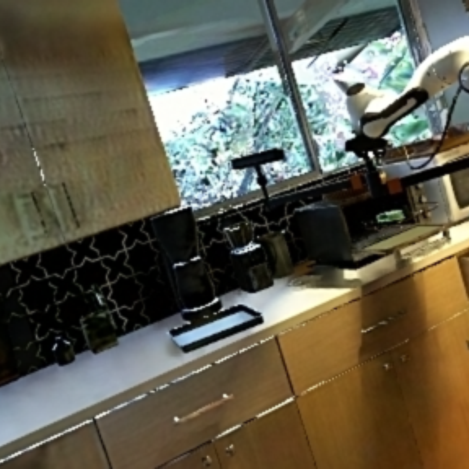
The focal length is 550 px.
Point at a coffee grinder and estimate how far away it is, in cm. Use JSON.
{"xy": [248, 256], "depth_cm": 219.8}
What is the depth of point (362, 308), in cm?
184.8
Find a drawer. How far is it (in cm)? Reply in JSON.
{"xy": [323, 352], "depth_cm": 178.9}
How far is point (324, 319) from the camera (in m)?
1.793
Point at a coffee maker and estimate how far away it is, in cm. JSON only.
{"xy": [179, 246], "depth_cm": 206.4}
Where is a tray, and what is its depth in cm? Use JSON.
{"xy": [197, 329], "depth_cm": 193.6}
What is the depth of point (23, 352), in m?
2.068
